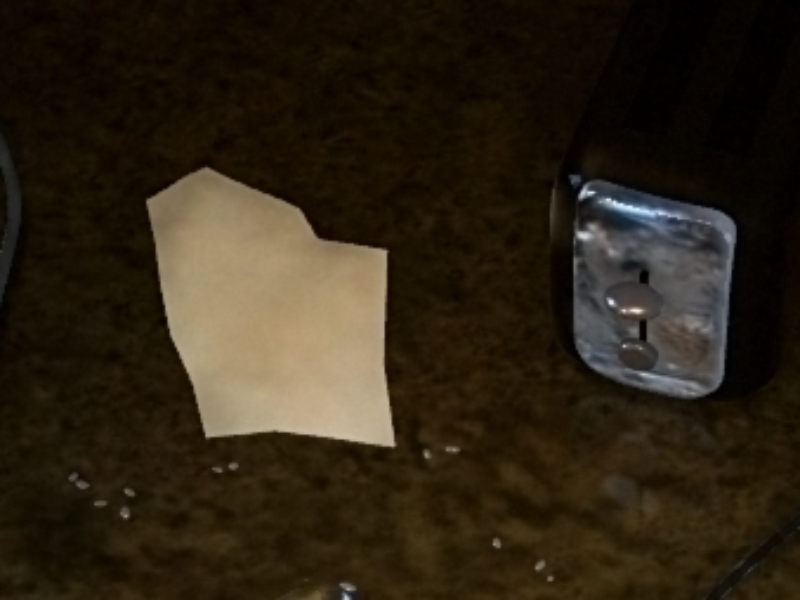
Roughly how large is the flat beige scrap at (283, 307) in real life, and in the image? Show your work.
Physical span ≈ 14.3 cm
Opposite edges: (165, 312), (384, 303)
Span in the image = √((384 - 165)² + (312 - 303)²) = 219 px
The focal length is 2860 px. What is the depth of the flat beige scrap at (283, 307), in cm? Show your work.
Depth = focal length × physical span / span in the image = 2860 × 14.3 / 219 = 186.7 cm
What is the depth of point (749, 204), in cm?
173.2
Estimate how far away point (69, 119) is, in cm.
197.9
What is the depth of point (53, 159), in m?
1.958
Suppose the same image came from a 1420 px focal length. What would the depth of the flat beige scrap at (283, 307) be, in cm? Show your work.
Depth = focal length × physical span / span in the image = 1420 × 14.3 / 219 = 92.7 cm
